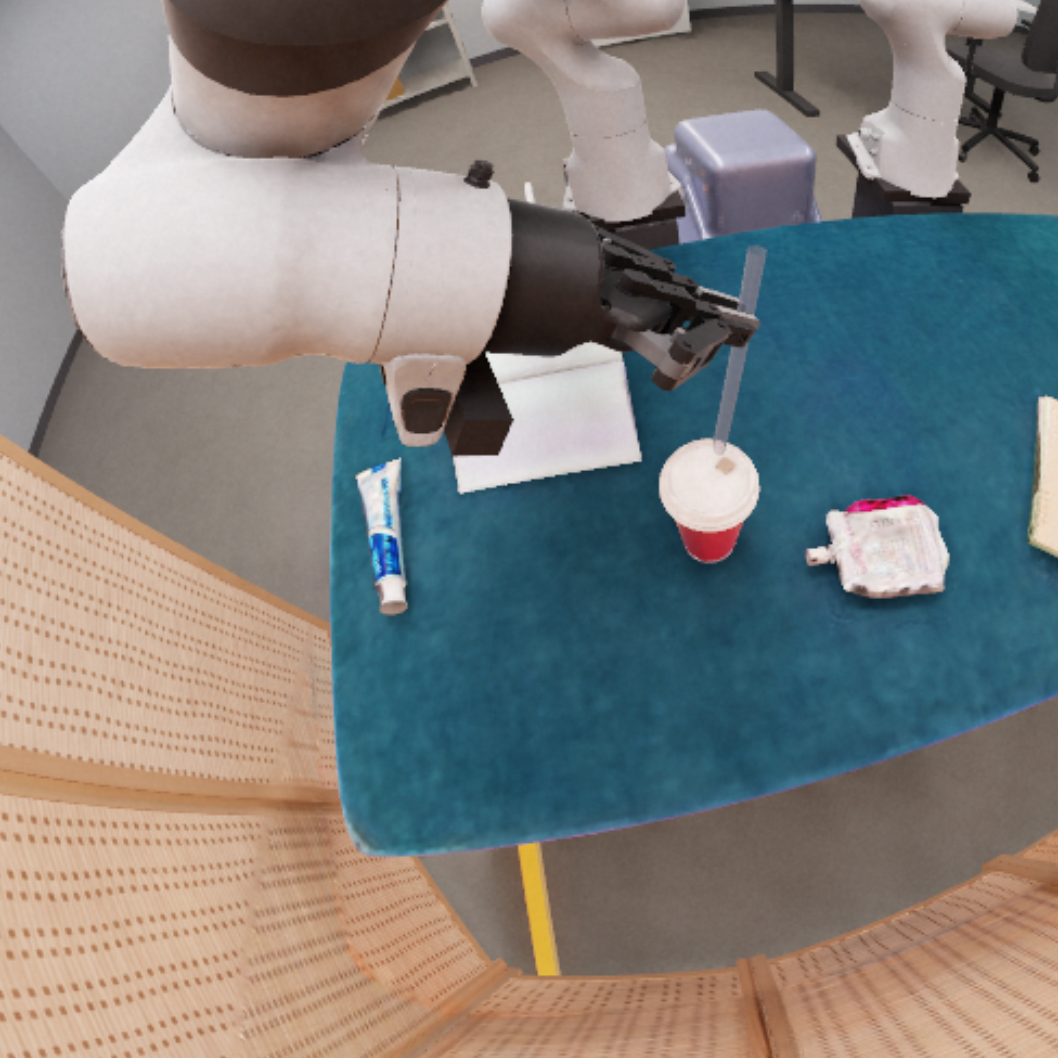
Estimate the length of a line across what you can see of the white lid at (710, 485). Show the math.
True size ≈ 7.9 cm
Endpoints: (659, 485), (758, 485)
Size in pixels = 758 - 659 = 99 px
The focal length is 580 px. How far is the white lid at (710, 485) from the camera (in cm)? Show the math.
Distance = focal length × true size / size in pixels = 580 × 7.9 / 99 = 46.3 cm
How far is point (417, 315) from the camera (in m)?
0.20
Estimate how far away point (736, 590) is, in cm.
53.8
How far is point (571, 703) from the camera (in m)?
0.53
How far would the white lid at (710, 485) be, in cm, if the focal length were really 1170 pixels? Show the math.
Distance = focal length × true size / size in pixels = 1170 × 7.9 / 99 = 93.4 cm
